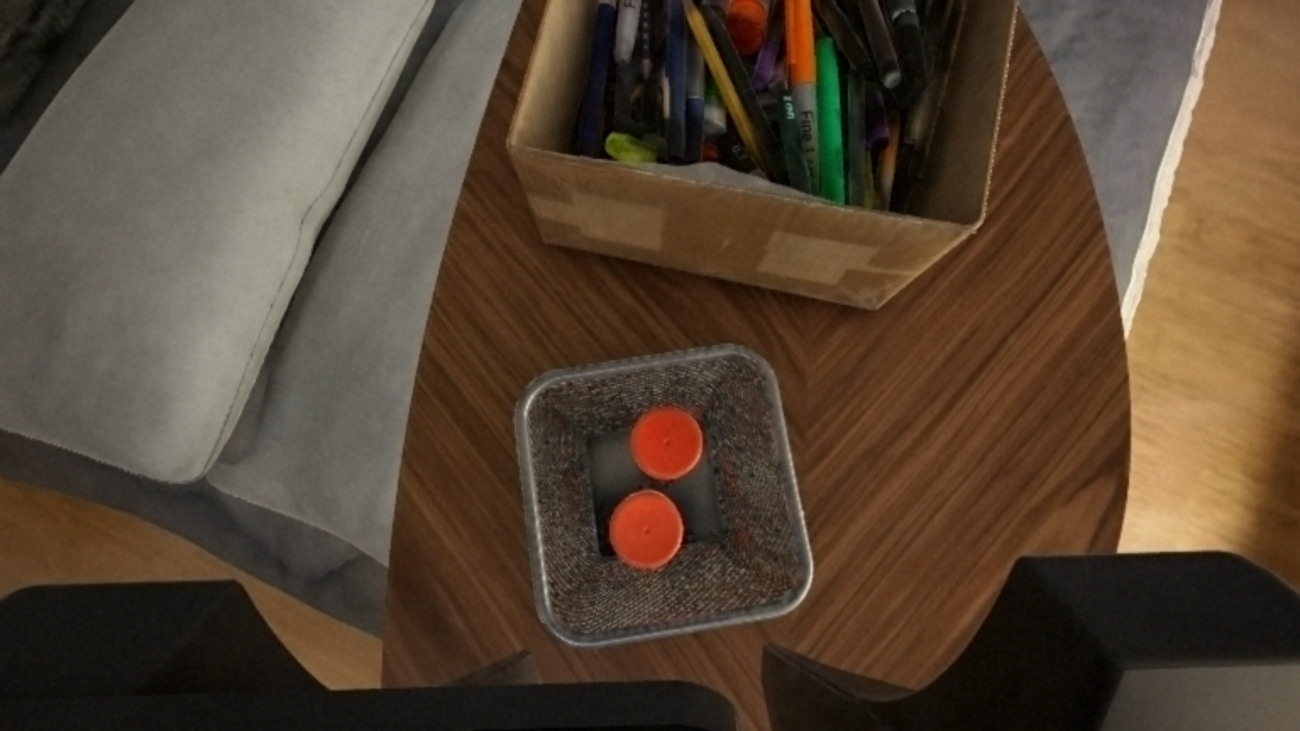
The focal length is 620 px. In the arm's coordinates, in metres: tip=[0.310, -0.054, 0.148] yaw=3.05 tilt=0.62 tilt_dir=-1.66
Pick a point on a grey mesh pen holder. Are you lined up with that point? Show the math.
Grey mesh pen holder: at (706, 525)
Where the gripper would land if lowered straight down: (650, 581)
Error right in the image ≈ 0.030 m
Error up in the image ≈ 0.021 m
Image right, in the arm's axes = (cos(yaw), sin(yaw)) = (cos(3.05), sin(3.05)) = (-0.996, 0.091)
Image up, in the arm's axes = (-sin(yaw), cos(yaw)) = (-0.091, -0.996)
Move = error right · image right + error up · image up = 0.030 · (-0.996, 0.091) + 0.021 · (-0.091, -0.996) = (-0.032, -0.018) m
Target = tip + move = (0.310, -0.054) + (-0.032, -0.018) = (0.278, -0.072) m
Length of the move = √((-0.032)² + (-0.018)²) = 0.037 m
Lined up (within 0.02 m)? 0.037 ≥ 0.02, so no
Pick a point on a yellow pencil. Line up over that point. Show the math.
Yellow pencil: at (743, 127)
Where the gripper would land if lowered straight down: (650, 581)
Error right in the image ≈ 0.055 m
Error up in the image ≈ 0.224 m
Image right, in the arm's axes = (cos(yaw), sin(yaw)) = (cos(3.05), sin(3.05)) = (-0.996, 0.091)
Image up, in the arm's axes = (-sin(yaw), cos(yaw)) = (-0.091, -0.996)
Move = error right · image right + error up · image up = 0.055 · (-0.996, 0.091) + 0.224 · (-0.091, -0.996) = (-0.075, -0.218) m
Target = tip + move = (0.310, -0.054) + (-0.075, -0.218) = (0.235, -0.272) m
Length of the move = √((-0.075)² + (-0.218)²) = 0.231 m
Lined up before the move (within 0.02 m)? 0.231 ≥ 0.02, so no
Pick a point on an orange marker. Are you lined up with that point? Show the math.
Orange marker: at (799, 58)
Where the gripper would land if lowered straight down: (650, 581)
Error right in the image ≈ 0.084 m
Error up in the image ≈ 0.256 m
Image right, in the arm's axes = (cos(yaw), sin(yaw)) = (cos(3.05), sin(3.05)) = (-0.996, 0.091)
Image up, in the arm's axes = (-sin(yaw), cos(yaw)) = (-0.091, -0.996)
Move = error right · image right + error up · image up = 0.084 · (-0.996, 0.091) + 0.256 · (-0.091, -0.996) = (-0.107, -0.247) m
Target = tip + move = (0.310, -0.054) + (-0.107, -0.247) = (0.203, -0.301) m
Length of the move = √((-0.107)² + (-0.247)²) = 0.269 m
Lined up (within 0.02 m)? 0.269 ≥ 0.02, so no
